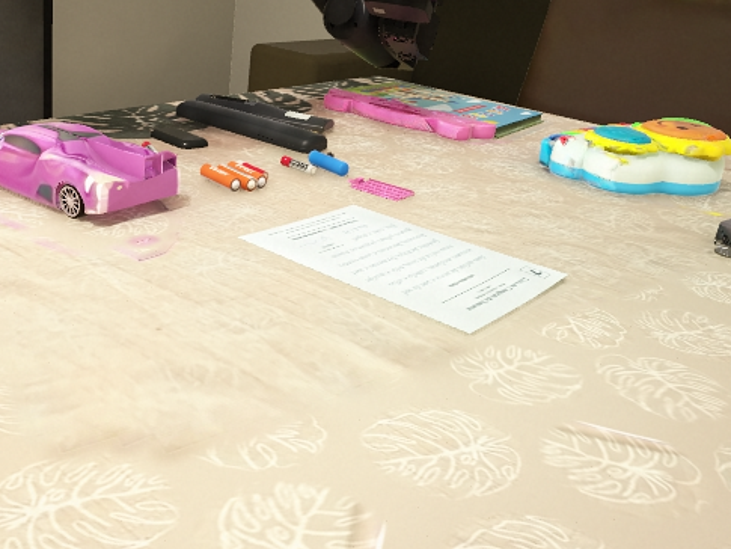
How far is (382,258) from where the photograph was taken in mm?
694

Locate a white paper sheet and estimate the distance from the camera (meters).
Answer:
(427, 273), 0.676 meters

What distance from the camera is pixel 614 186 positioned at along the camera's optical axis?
96.9 cm

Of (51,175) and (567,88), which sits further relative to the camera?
(567,88)

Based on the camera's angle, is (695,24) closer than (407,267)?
No

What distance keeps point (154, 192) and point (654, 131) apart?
58.2 centimetres

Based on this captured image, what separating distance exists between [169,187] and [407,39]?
19.83 inches

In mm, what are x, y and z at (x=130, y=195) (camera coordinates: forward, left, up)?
(693, 188, 63)

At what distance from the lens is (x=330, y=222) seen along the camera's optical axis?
0.76m

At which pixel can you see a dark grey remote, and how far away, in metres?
(240, 118), 1.009 metres

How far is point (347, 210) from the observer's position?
79.6 cm

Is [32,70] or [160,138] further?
[32,70]

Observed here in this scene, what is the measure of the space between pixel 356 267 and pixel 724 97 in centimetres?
101.7

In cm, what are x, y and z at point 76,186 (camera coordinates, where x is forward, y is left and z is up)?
(67.5, 22.5, 6.9)

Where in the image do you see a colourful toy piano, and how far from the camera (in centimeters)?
[645, 151], 95.9 centimeters

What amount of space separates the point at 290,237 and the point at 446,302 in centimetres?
15.4

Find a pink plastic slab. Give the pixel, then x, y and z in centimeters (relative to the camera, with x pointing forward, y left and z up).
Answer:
[373, 187], at (86.8, -0.7, 8.6)

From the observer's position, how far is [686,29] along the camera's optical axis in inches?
58.00

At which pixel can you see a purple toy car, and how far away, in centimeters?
[36,165], 70.2 centimeters

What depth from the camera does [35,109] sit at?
124.7cm

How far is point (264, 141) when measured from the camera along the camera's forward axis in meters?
0.99

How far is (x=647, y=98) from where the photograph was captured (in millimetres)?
1501
